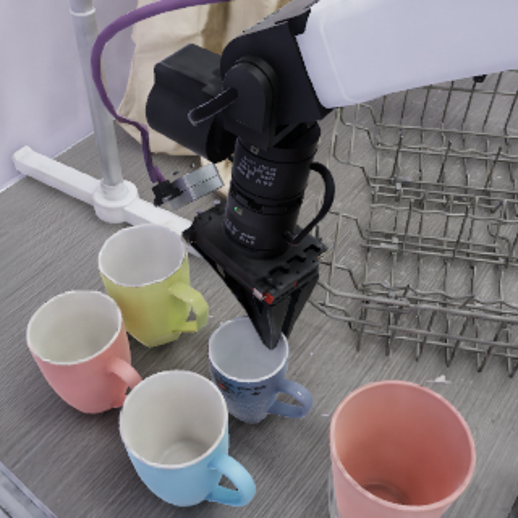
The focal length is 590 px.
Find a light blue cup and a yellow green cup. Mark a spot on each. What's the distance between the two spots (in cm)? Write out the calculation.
Light blue cup: pixel (172, 439), depth: about 53.5 cm
Yellow green cup: pixel (156, 303), depth: about 55.3 cm
Gap across the image: about 12.3 cm
Depth gap = 55.3 - 53.5 = 1.8 cm
Total distance = sqrt(gap across the image^2 + depth gap^2) = sqrt(12.3^2 + 1.8^2) = 12.4 cm
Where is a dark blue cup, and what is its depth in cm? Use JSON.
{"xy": [248, 382], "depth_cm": 48.5}
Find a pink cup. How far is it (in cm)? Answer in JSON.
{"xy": [376, 449], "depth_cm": 44.6}
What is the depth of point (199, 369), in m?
0.601
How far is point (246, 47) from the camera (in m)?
0.338
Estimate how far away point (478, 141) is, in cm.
84.2
